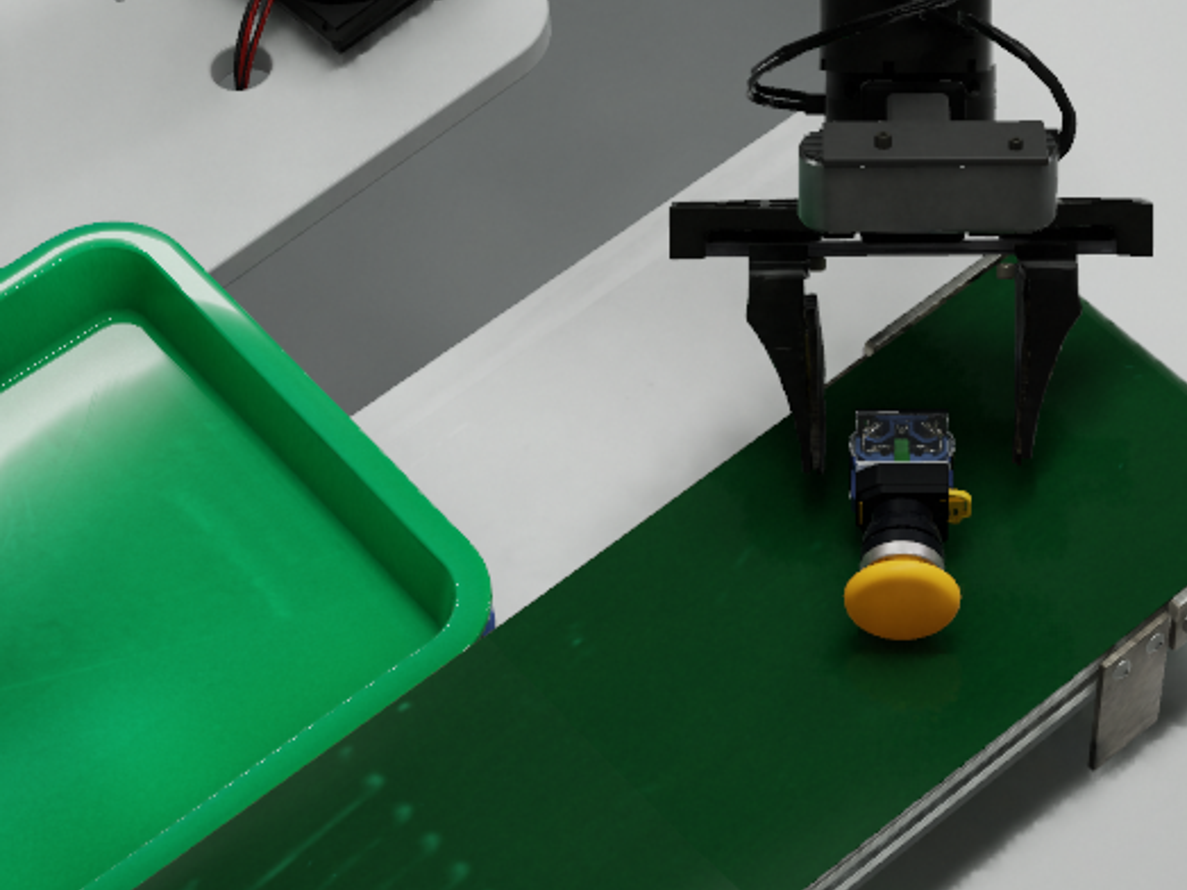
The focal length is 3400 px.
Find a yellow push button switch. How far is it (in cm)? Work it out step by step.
Location: (890, 602)
Edge pixels: (905, 640), (912, 409)
Apparent size = sqrt((912 - 905)**2 + (640 - 409)**2) = 231 px
Actual size ~ 8.1 cm
Depth = focal length * actual size / apparent size = 3400 * 8.1 / 231 = 119.2 cm
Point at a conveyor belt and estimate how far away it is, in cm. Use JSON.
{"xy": [1122, 666], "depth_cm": 112.5}
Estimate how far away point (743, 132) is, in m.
2.351
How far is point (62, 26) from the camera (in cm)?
141.1
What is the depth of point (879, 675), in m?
1.120
